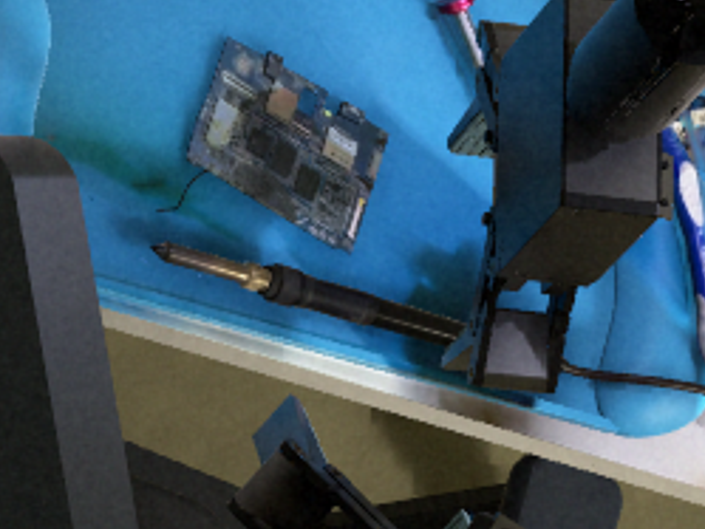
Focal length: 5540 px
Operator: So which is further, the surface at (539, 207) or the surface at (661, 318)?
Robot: Looking at the surface at (539, 207) and the surface at (661, 318), the one further back is the surface at (661, 318).
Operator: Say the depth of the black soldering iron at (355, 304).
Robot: The camera sees the black soldering iron at (355, 304) at a depth of 2.4 metres.
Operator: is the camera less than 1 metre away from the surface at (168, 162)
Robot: no
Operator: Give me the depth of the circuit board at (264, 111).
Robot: The distance from the camera to the circuit board at (264, 111) is 2.4 metres.
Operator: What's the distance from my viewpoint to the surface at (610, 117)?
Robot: The surface at (610, 117) is at a depth of 2.1 metres.
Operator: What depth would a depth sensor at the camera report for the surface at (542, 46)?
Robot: Judging by eye, the surface at (542, 46) is 2.2 metres from the camera.
